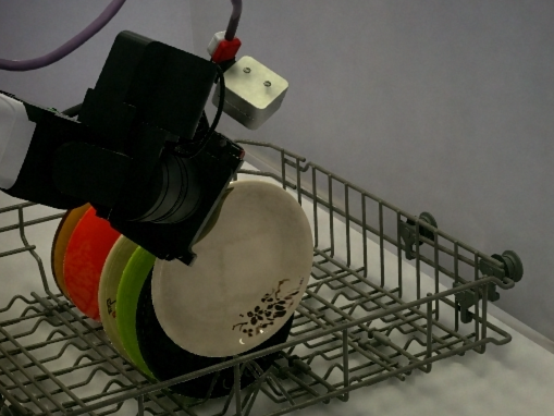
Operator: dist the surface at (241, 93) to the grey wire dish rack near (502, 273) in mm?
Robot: 333 mm
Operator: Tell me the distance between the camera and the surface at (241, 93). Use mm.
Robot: 1173 mm
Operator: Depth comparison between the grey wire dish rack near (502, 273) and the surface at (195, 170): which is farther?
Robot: The grey wire dish rack near (502, 273)
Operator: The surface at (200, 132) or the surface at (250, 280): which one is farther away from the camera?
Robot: The surface at (250, 280)
